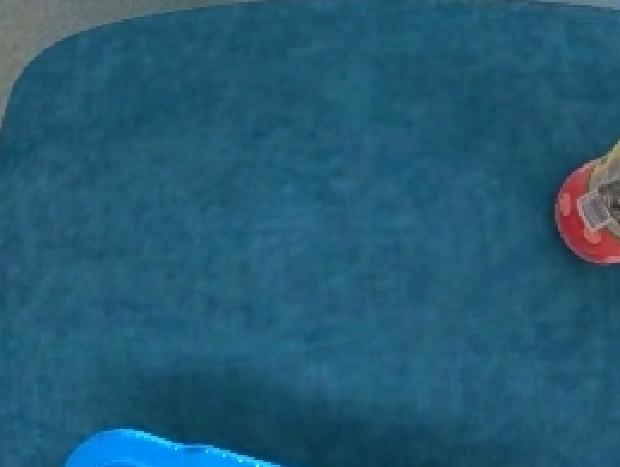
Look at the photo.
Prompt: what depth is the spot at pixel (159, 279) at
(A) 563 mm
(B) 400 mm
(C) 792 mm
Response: (B)

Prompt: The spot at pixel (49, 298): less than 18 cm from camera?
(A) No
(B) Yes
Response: (A)

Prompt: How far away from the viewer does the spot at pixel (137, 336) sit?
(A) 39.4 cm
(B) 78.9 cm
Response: (A)

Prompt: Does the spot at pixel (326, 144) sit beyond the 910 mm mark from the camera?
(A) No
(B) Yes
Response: (A)

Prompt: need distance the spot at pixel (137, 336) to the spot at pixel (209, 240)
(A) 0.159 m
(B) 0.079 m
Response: (B)

